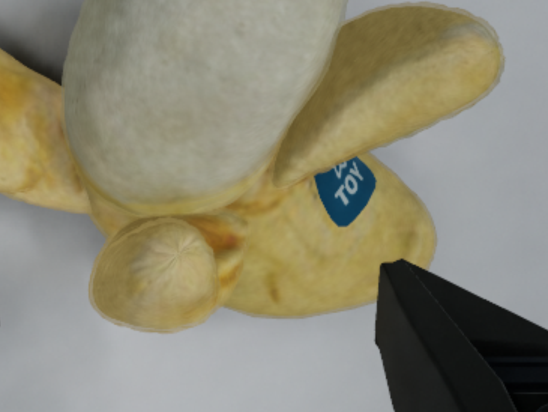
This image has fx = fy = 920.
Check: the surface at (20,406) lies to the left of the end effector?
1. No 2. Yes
2
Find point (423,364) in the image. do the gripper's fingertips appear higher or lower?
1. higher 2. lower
1
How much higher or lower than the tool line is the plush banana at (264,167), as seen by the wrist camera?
up 0.008 metres
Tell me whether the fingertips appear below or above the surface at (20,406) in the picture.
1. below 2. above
2
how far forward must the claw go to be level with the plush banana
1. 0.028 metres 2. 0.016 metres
1
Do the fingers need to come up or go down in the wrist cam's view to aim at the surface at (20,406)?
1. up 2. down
2
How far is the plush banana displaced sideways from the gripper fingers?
right 0.014 metres
